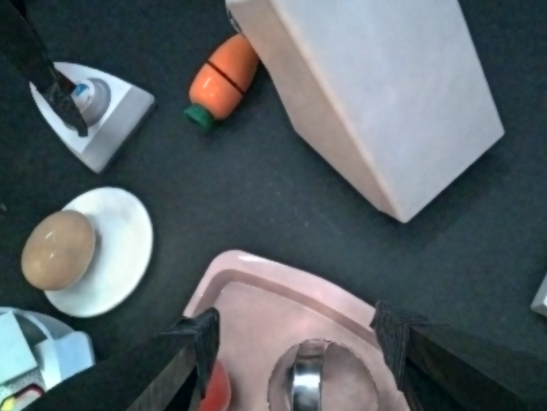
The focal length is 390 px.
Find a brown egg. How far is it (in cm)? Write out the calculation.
Position in the image: (62, 237)
Opposite edges: (39, 289), (78, 211)
Size in the image = √((78 − 39)² + (289 − 211)²) = 87 px
Real size ≈ 5.9 cm
Distance = focal length × real size / size in the image = 390 × 5.9 / 87 = 26.4 cm
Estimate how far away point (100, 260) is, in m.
0.297
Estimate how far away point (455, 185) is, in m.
0.239
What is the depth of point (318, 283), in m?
0.235
